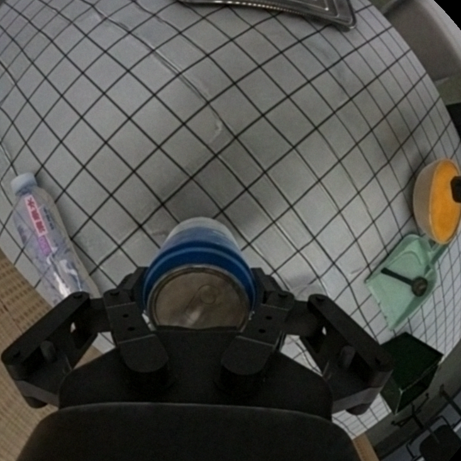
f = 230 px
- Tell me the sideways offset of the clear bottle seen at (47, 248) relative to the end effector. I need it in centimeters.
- 16.1 centimeters left to line up with the clear bottle seen at (47, 248).
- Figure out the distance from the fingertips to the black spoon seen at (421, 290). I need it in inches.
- Looks like 15.9 inches.
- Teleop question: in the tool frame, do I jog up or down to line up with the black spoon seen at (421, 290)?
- In gripper coordinates, pointing straight at the black spoon seen at (421, 290) requires the gripper to move down.
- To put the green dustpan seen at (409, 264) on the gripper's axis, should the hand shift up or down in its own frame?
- To aim directly at the green dustpan seen at (409, 264), the end effector must shift, in its own frame, down.
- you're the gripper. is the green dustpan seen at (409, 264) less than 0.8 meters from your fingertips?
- yes
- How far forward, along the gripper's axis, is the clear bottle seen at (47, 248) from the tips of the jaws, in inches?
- Roughly 2.2 inches.
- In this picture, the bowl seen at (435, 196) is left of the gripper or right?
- For the bowl seen at (435, 196), it's right.
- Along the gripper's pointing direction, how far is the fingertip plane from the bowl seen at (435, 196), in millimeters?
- That'd be 55 millimeters.
